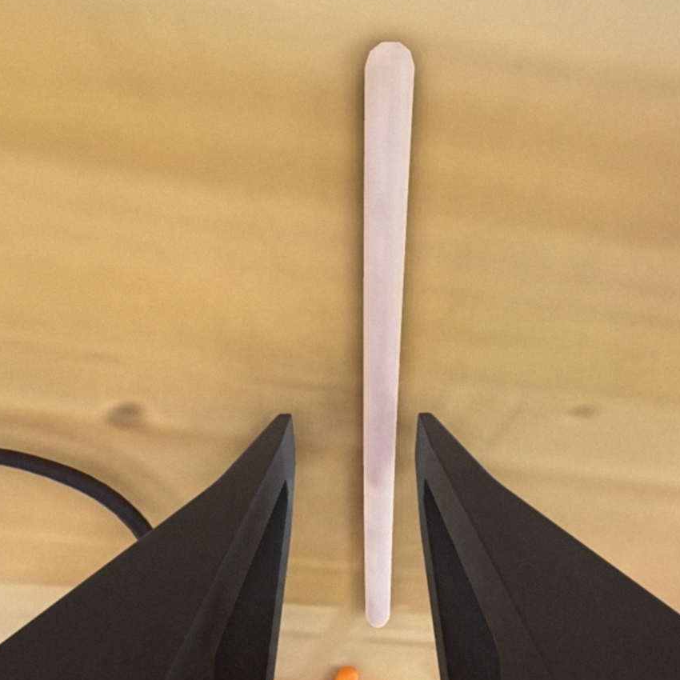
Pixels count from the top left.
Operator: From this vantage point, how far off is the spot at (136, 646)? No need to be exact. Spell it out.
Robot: five centimetres
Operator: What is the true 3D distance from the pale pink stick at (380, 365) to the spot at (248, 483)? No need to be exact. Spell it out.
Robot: four centimetres
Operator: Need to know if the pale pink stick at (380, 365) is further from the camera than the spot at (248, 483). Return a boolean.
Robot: true
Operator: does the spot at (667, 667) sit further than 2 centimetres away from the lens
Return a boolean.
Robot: true
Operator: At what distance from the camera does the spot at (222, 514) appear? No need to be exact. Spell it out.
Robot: seven centimetres
